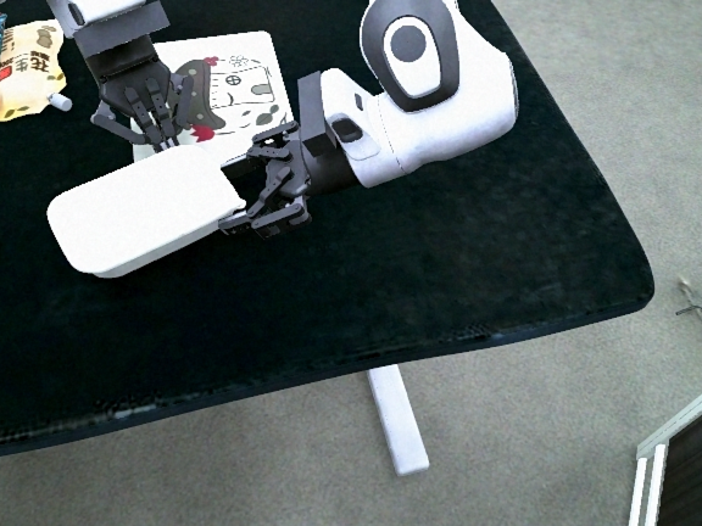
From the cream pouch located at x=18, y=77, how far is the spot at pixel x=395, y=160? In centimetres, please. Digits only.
53.9
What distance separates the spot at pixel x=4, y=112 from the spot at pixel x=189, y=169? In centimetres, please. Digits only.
29.4
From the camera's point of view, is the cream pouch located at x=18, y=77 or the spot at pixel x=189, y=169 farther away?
cream pouch located at x=18, y=77
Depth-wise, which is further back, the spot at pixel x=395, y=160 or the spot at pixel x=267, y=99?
spot at pixel x=267, y=99
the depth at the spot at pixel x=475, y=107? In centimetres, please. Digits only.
60.2
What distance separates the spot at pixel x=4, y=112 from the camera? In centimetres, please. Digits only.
81.9
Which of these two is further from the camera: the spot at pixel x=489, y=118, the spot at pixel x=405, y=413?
spot at pixel x=405, y=413
